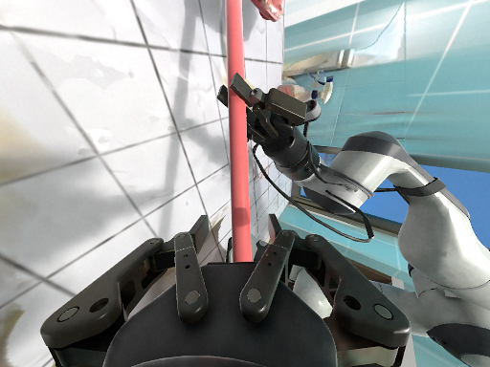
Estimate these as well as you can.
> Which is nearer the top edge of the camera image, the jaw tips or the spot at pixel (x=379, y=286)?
the jaw tips
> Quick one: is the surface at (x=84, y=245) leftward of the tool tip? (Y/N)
Y
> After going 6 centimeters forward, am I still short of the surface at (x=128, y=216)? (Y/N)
Y
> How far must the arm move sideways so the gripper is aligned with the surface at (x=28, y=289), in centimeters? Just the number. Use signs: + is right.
-31.8
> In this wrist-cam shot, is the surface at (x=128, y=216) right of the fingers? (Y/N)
N
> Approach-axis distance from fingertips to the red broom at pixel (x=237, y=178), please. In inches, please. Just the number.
1.1
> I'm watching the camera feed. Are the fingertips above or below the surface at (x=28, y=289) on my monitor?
above
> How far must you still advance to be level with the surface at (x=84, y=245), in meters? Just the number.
0.069
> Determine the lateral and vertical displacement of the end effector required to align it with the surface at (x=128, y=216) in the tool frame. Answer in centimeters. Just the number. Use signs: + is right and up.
(-23.8, -5.8)
